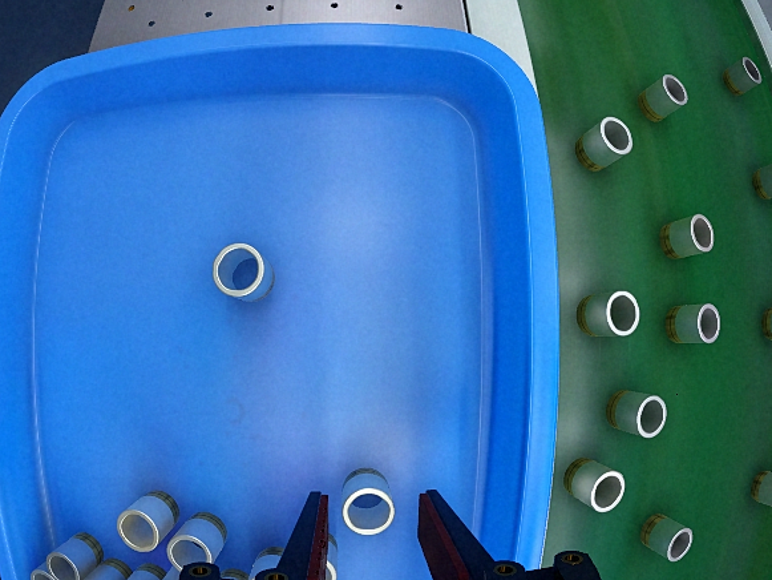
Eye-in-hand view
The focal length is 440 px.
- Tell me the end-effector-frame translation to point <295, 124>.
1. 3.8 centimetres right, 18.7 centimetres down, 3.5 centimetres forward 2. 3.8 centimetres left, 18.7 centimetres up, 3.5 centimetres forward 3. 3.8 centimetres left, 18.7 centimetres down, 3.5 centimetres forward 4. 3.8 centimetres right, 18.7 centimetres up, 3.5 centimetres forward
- 2.
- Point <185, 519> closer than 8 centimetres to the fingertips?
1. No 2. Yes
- 1.
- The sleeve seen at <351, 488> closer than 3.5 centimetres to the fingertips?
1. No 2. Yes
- 2.
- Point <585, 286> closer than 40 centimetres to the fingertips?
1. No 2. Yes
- 2.
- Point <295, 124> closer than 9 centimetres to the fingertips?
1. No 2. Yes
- 1.
